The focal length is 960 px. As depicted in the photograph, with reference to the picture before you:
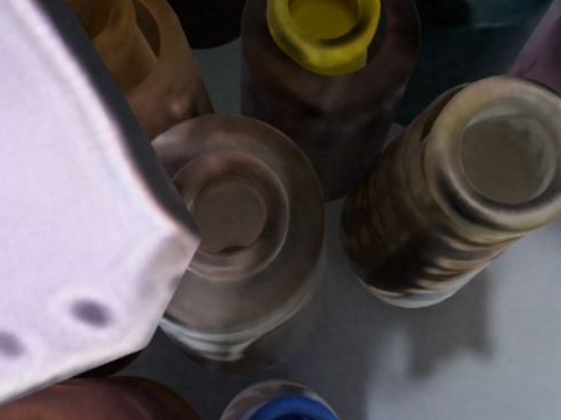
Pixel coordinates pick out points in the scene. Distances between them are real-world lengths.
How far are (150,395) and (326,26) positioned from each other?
0.100m

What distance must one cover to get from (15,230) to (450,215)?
8.4 centimetres

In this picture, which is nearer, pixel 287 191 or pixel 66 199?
pixel 66 199

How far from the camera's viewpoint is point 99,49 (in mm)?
204

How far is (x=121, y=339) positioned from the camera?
0.167 m

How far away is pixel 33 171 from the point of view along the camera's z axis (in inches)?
6.37

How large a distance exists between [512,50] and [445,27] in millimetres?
27

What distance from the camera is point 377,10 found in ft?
0.667

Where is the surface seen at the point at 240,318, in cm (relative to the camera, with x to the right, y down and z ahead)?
(-0.8, 2.1, 18.8)

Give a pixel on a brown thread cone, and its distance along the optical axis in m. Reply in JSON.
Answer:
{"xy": [509, 176], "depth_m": 0.228}

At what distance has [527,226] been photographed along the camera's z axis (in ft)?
0.606

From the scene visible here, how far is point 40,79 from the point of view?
0.157m

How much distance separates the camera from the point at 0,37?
6.16 inches

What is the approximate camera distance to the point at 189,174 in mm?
183

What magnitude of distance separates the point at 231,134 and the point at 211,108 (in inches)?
2.67

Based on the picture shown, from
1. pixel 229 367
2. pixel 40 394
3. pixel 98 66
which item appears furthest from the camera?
pixel 229 367

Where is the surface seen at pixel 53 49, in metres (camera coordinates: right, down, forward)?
(-0.036, -0.026, 0.155)

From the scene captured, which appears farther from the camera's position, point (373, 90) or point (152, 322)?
point (373, 90)
